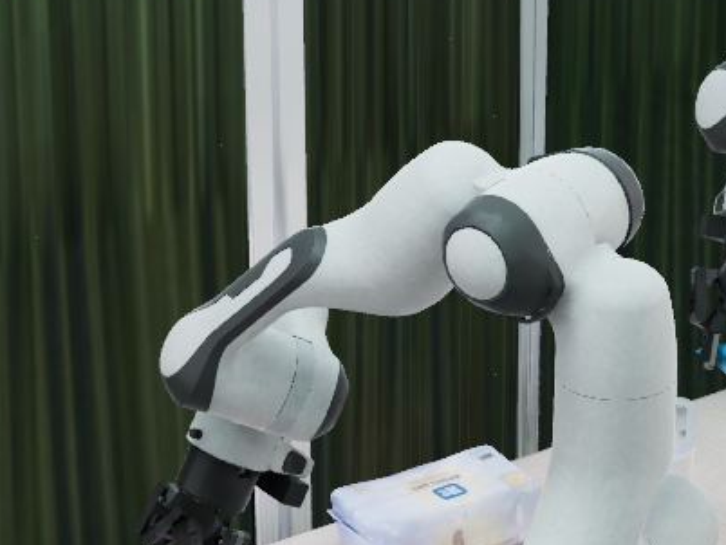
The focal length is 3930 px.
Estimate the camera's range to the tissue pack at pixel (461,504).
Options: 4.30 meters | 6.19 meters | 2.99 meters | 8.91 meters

4.30 meters

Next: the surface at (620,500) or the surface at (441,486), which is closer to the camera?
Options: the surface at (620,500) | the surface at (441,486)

the surface at (620,500)

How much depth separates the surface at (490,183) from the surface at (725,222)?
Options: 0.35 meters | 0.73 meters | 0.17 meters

0.73 meters

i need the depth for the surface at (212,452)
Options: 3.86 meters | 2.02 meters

3.86 meters

